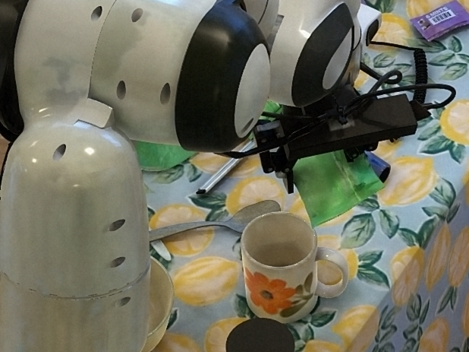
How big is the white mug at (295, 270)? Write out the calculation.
Actual span ~ 12.1 cm
Opposite edges: (290, 213), (301, 318)
Span in pixels = sqrt((301 - 290)**2 + (318 - 213)**2) = 106 px
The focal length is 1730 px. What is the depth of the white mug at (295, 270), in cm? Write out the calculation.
Distance from the camera = focal length * actual span / span in pixels = 1730 * 12.1 / 106 = 197.5 cm
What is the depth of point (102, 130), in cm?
121.1
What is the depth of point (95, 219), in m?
1.198
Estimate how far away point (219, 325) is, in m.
1.954
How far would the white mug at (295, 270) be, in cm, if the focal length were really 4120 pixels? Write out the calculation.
Distance from the camera = focal length * actual span / span in pixels = 4120 * 12.1 / 106 = 470.3 cm
